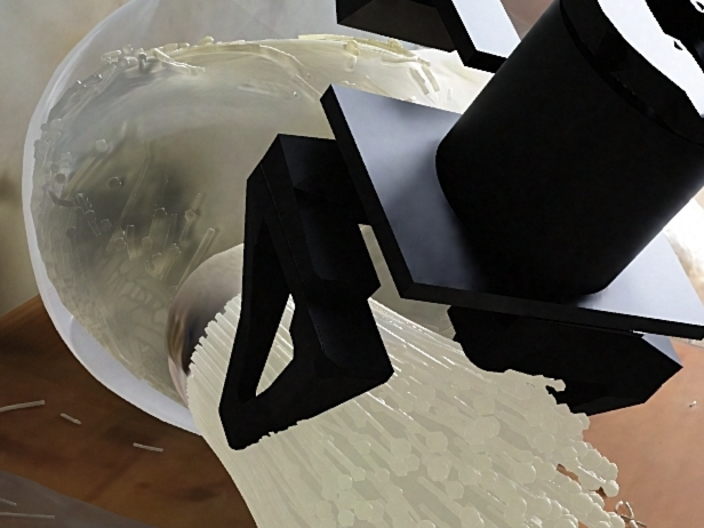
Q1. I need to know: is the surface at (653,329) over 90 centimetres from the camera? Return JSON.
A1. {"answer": false}

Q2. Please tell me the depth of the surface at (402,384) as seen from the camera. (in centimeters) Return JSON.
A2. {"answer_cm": 40.8}

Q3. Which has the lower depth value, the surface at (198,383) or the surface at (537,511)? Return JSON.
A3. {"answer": "surface at (537,511)"}

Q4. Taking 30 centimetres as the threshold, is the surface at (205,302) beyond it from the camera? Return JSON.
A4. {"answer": true}

